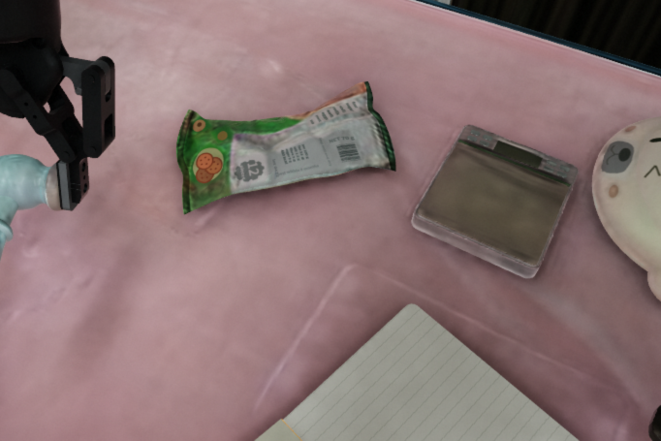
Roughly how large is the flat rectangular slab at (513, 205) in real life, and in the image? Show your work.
Actual size: about 10.9 cm
Endpoints: (437, 170), (557, 225)
Apparent size = sqrt((557 - 437)^2 + (225 - 170)^2) = 132 px
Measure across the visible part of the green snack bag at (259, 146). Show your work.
Actual size: about 19.2 cm
Endpoints: (178, 163), (383, 121)
Apparent size = sqrt((383 - 178)^2 + (163 - 121)^2) = 209 px
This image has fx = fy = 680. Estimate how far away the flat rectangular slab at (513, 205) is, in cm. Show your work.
Distance = focal length * actual size / apparent size = 680 * 10.9 / 132 = 56.2 cm
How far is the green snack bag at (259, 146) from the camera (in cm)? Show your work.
Distance = focal length * actual size / apparent size = 680 * 19.2 / 209 = 62.5 cm
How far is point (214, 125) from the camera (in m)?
0.623
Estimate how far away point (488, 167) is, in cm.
60.3
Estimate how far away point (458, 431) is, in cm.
44.9
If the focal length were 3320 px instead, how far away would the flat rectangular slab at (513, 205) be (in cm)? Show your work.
Distance = focal length * actual size / apparent size = 3320 * 10.9 / 132 = 274.2 cm
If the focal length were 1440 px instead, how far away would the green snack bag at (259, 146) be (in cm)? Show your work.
Distance = focal length * actual size / apparent size = 1440 * 19.2 / 209 = 132.3 cm
